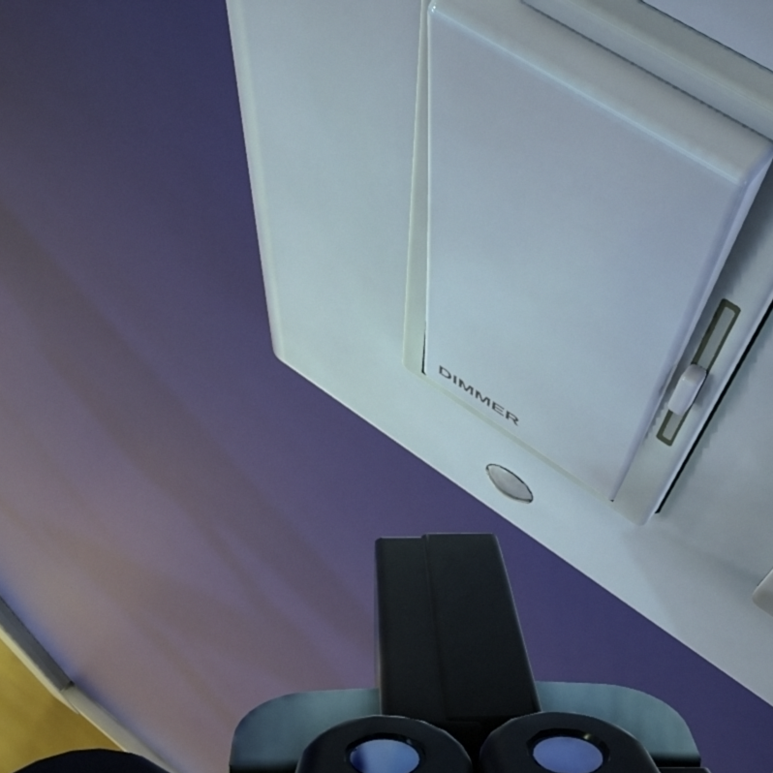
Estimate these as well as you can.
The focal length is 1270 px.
Please report the left/right offset of point [91, 264] from the gripper. Use centimetres. A rough figure will do. Count right as positive.
-5
How far must the fingertips go to be at point [201, 27]? Use centimetres. A rough figure will do.
7
What's the depth of point [576, 597] in this frame? Use centimetres. A rough figure will do.
19
Would the gripper still be short of point [91, 264] after advancing 5 cm in the direction it points? Yes or no?
Yes
